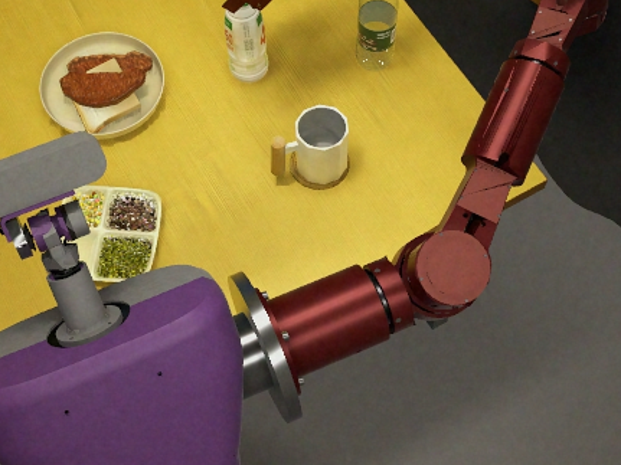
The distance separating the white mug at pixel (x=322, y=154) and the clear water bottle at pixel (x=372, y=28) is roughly 24 centimeters.
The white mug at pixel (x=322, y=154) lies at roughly 163 centimeters from the camera.
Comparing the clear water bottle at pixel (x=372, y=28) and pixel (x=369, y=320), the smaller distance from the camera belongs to pixel (x=369, y=320).
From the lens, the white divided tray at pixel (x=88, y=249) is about 167 centimeters away.
